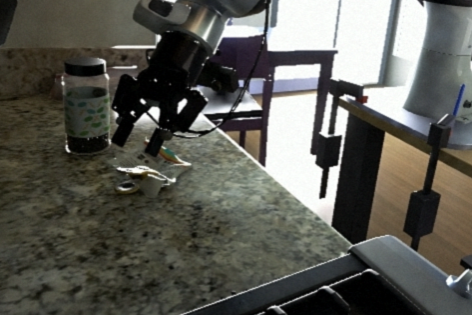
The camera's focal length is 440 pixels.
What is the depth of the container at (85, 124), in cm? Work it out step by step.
True size ≈ 12.8 cm
Endpoints: (84, 77), (87, 154)
Size in pixels = sqrt((87 - 84)^2 + (154 - 77)^2) = 77 px
Depth = focal length * true size / size in pixels = 440 * 12.8 / 77 = 73.1 cm
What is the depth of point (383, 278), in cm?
46.2
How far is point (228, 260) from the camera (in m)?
0.500
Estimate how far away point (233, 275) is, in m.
0.477
